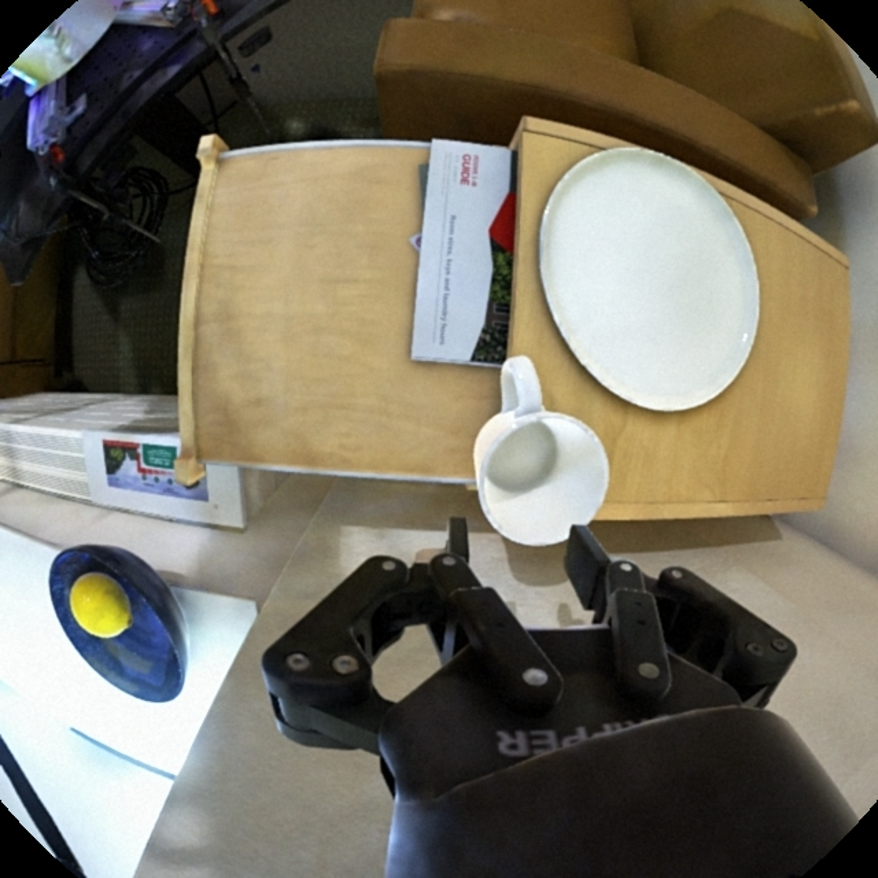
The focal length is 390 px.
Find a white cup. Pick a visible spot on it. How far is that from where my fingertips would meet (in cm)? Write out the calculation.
Where the fingertips would meet: pixel (515, 538), depth ≈ 16.7 cm
White cup: pixel (532, 453), depth ≈ 34.3 cm
Ahead = object depth - fingertip depth = 34.3 - 16.7 = 17.6 cm
Right of the fingertips ≈ 5.0 cm
Down from the fingertips ≈ -3.1 cm
Distance = √(ahead² + right² + down²) = √(17.6² + 5.0² + (-3.1)²) = 18.6 cm
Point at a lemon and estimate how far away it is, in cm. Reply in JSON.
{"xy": [88, 600], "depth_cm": 24.8}
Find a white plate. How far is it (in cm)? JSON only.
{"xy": [616, 250], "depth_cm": 30.7}
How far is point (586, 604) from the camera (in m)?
0.13
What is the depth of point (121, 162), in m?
0.27
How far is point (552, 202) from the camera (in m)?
0.29
